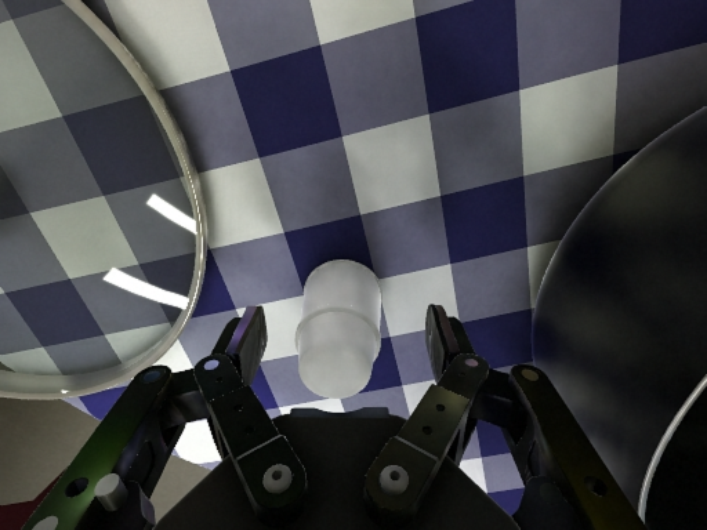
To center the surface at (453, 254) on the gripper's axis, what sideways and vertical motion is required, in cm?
Aligning the claw with the surface at (453, 254) in the gripper frame takes 6.0 centimetres to the right and 1.6 centimetres up.

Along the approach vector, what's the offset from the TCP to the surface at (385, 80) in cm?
About 3.5 centimetres.

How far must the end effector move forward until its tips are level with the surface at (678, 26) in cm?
I'd say 3.4 centimetres.

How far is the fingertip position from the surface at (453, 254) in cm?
That's about 7.1 centimetres.

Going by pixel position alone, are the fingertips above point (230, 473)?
Yep.

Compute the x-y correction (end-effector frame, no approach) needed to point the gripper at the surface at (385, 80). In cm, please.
Move 1.9 centimetres to the right and 10.3 centimetres up to align with the surface at (385, 80).

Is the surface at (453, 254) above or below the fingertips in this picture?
In the picture, the surface at (453, 254) is above the fingertips.

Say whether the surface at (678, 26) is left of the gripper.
Nope

